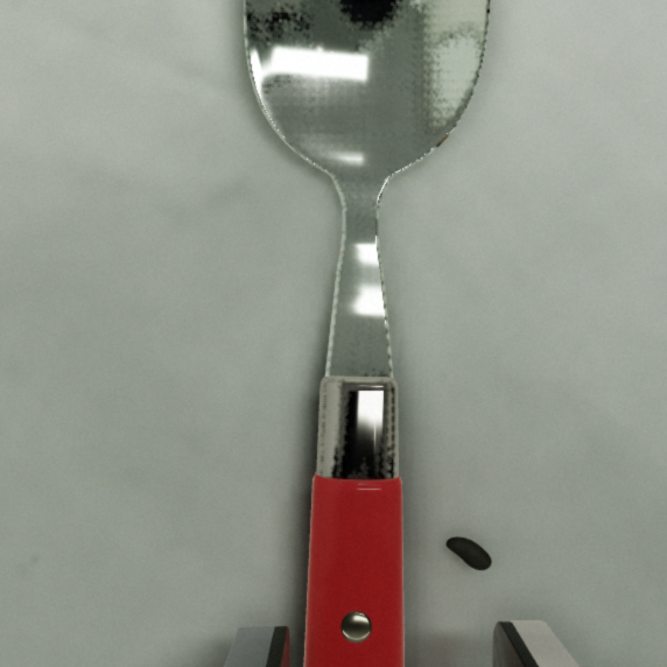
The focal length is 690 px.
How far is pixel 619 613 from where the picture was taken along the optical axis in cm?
11.9

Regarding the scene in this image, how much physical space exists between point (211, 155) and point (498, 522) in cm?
7.7

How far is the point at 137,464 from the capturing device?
11.6cm

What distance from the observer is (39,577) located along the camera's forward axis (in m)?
0.116

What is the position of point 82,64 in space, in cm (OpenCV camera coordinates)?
(-4.2, -4.6, 11.2)

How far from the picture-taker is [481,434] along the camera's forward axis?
11.7 cm

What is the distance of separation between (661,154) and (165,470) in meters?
0.099

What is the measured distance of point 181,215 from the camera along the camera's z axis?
0.114m

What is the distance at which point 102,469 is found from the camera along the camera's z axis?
116 mm

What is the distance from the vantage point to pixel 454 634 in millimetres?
118

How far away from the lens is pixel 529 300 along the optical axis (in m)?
0.116

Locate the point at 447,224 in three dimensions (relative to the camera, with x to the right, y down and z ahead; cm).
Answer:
(1.9, -1.9, 11.5)

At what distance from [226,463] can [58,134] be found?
6.2 centimetres

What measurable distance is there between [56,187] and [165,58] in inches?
1.11

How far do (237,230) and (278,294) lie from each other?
1.3 cm

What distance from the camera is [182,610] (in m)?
0.117

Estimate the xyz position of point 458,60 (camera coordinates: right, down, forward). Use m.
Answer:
(0.020, -0.044, 0.108)
